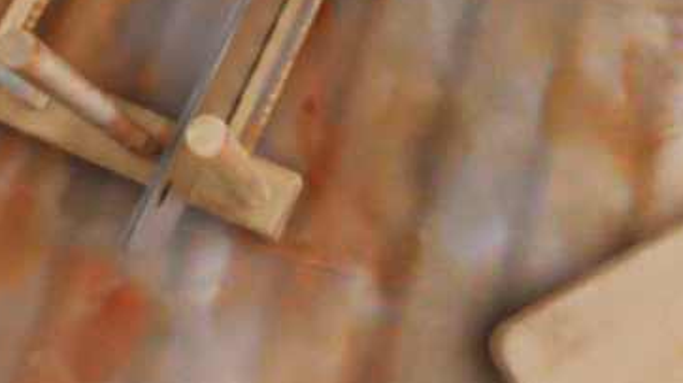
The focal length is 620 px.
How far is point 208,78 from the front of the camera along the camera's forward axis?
143 mm

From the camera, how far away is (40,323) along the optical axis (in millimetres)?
229

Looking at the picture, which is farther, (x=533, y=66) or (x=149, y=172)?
(x=533, y=66)

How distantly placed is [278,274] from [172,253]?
0.040m

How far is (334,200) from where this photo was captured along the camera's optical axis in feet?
0.780

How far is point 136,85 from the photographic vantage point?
24.5cm

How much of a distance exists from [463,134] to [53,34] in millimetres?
168

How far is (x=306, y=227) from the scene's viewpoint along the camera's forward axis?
0.236m

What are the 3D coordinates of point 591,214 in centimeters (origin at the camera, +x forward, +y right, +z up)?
(23.8, 9.5, -0.9)

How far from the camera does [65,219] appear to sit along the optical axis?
23.6 centimetres

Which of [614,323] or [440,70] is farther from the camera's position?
[440,70]

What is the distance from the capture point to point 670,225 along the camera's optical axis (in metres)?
0.232

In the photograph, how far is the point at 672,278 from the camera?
216 millimetres

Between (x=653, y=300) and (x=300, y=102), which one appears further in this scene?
(x=300, y=102)

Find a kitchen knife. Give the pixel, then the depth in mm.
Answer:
(166,193), 158 mm

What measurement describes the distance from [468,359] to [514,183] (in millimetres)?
68

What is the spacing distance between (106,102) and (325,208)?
0.092 meters

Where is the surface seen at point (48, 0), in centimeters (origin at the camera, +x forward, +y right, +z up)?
(24.3, -11.5, 7.5)
